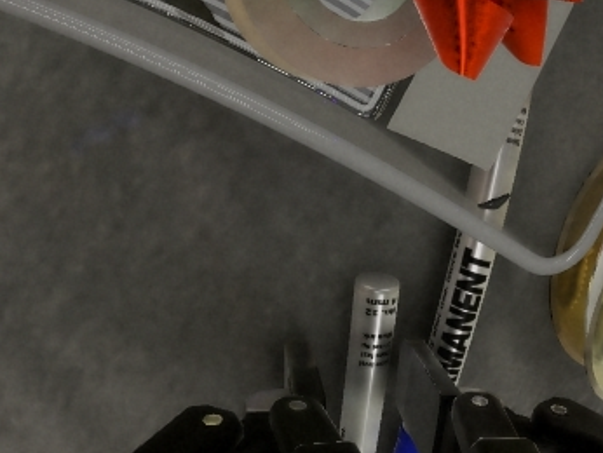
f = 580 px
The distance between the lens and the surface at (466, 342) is 6.5 in.
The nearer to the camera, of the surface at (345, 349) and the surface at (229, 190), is the surface at (229, 190).
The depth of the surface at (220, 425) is 4.3 in.
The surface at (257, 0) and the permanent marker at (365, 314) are 3.4 in apart.
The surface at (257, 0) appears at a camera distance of 4.4 in.
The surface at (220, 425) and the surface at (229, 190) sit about 2.4 in from each other.
